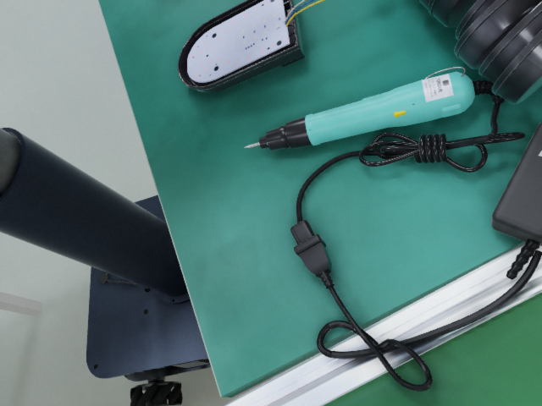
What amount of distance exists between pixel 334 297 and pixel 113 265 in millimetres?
615

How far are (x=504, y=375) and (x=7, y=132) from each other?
2.409 ft

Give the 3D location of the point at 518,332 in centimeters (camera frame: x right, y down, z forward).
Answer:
(21.1, 11.1, 39.5)

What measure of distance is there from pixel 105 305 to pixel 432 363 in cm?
103.6

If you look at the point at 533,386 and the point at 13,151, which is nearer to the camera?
the point at 533,386

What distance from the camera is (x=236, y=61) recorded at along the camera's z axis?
0.60 m

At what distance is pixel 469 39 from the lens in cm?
42.8

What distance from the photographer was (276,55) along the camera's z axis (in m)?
0.56

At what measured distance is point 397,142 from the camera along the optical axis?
1.586ft

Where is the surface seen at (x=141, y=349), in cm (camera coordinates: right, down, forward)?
(-32.3, 36.7, 115.7)

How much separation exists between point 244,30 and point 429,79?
265mm

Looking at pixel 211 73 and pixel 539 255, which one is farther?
pixel 211 73

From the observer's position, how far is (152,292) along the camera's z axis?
1.21 m

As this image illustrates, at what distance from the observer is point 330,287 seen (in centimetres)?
45.0

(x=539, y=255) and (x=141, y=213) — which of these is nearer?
(x=539, y=255)

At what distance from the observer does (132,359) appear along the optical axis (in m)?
1.16

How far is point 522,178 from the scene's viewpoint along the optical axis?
403mm
